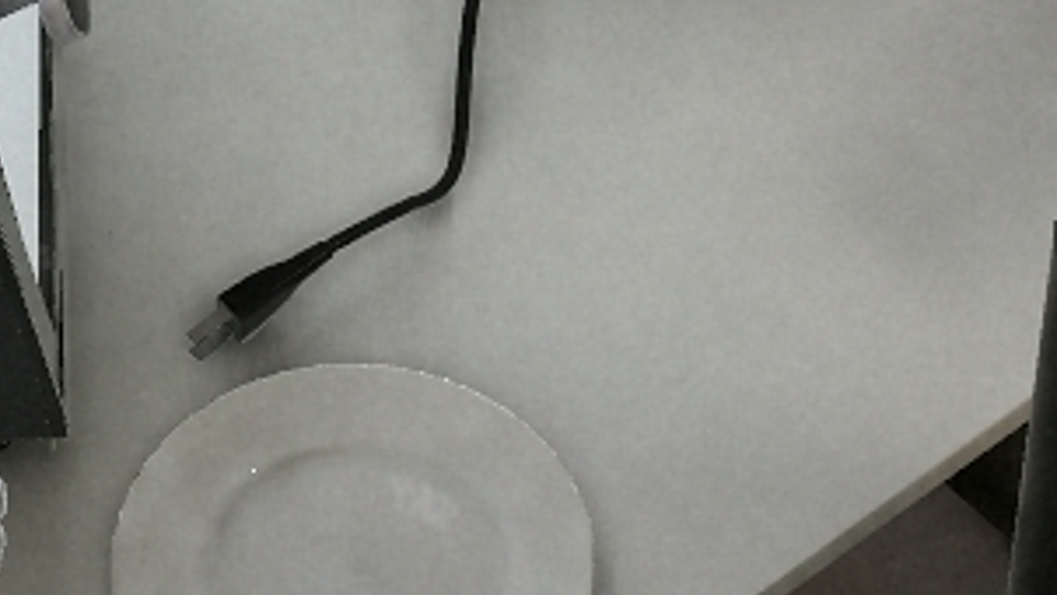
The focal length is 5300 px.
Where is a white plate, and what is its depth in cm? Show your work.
Location: (309, 551)
Opposite edges: (112, 565), (594, 565)
Span in the image = 594 - 112 = 482 px
True span: about 17.0 cm
Depth = focal length * true span / span in the image = 5300 * 17.0 / 482 = 186.9 cm
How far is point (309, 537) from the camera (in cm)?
189.2
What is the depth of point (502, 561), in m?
1.879
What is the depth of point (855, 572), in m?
2.763
